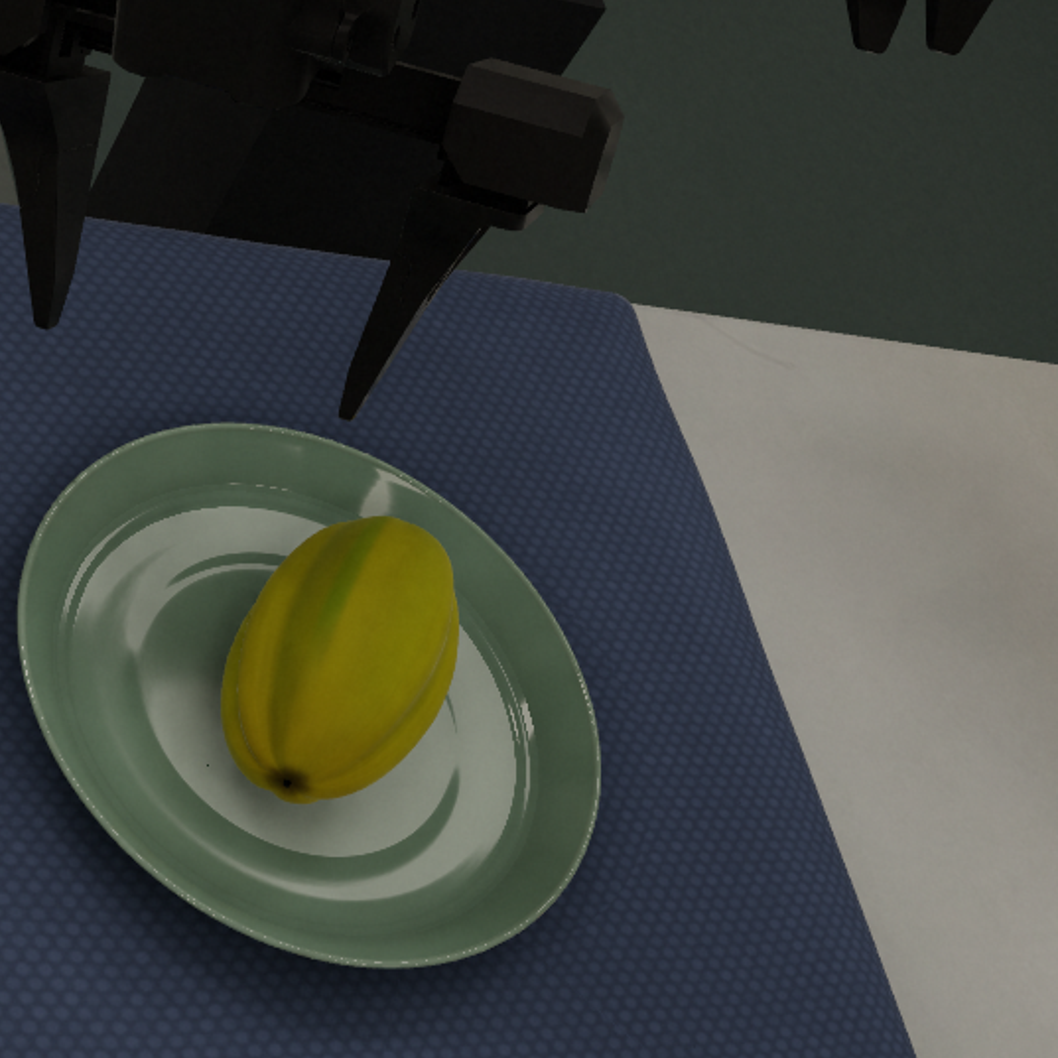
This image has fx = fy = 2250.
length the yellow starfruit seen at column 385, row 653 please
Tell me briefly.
Roughly 9.6 cm at its longest.
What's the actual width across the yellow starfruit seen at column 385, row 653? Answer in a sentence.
I'd estimate 6.5 cm.
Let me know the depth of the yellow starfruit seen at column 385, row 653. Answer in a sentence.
The camera is 65.6 cm from the yellow starfruit seen at column 385, row 653.
